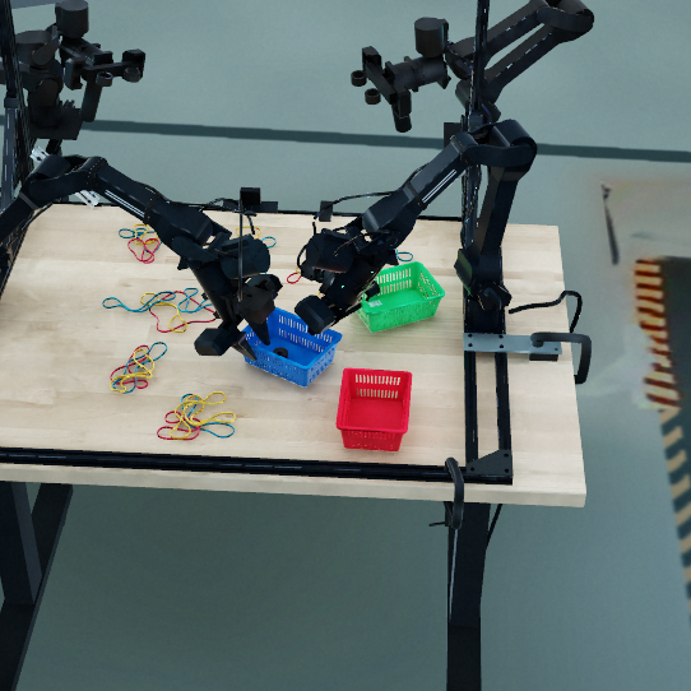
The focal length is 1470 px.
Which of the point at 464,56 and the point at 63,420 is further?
the point at 464,56

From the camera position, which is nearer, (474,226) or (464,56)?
(474,226)

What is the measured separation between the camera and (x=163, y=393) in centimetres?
250.3

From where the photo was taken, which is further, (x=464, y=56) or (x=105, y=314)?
(x=464, y=56)

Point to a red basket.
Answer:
(374, 427)

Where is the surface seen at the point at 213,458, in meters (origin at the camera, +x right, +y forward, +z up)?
(-0.211, 2.351, -0.180)

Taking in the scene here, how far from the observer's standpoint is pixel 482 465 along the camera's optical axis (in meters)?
2.338

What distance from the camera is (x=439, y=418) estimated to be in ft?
8.069

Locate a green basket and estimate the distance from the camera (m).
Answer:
(386, 305), 2.696 m

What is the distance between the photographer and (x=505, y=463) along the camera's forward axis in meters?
2.343

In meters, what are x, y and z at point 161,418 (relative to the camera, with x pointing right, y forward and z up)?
(-0.307, 2.453, -0.122)

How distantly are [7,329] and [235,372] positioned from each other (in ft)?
1.408

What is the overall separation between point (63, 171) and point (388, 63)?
817mm

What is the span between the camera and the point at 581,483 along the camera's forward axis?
92.20 inches

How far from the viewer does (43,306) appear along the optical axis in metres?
2.687

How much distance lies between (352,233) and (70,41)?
949 millimetres

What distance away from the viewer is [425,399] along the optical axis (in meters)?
2.497

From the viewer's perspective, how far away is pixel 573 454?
2395mm

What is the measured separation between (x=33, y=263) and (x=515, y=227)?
0.935 m
